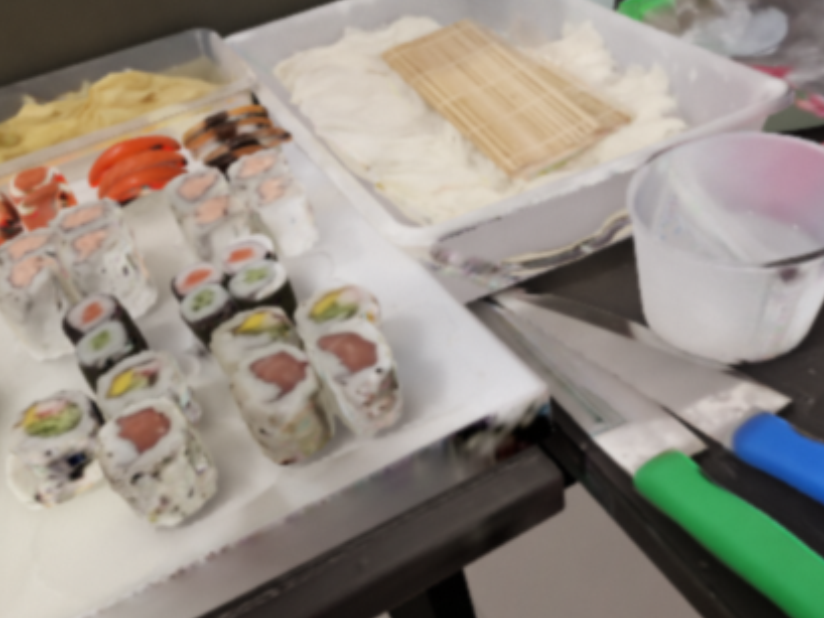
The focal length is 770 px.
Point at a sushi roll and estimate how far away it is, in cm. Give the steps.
Location: (89, 248)
Edge pixels: (76, 289), (141, 257)
Apparent size = √((141 - 76)² + (289 - 257)²) = 72 px
Physical size ≈ 4.0 cm
Distance from the camera = focal length × physical size / apparent size = 770 × 4.0 / 72 = 42.8 cm
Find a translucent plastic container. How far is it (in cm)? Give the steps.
Location: (746, 244)
Edge pixels: (749, 132), (749, 361)
Apparent size = 361 - 132 = 229 px
Physical size ≈ 14.1 cm
Distance from the camera = focal length × physical size / apparent size = 770 × 14.1 / 229 = 47.4 cm
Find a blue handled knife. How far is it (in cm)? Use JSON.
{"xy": [722, 395], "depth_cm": 42.2}
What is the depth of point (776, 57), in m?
0.608
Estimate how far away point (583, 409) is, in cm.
42.8
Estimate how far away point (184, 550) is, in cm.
33.5
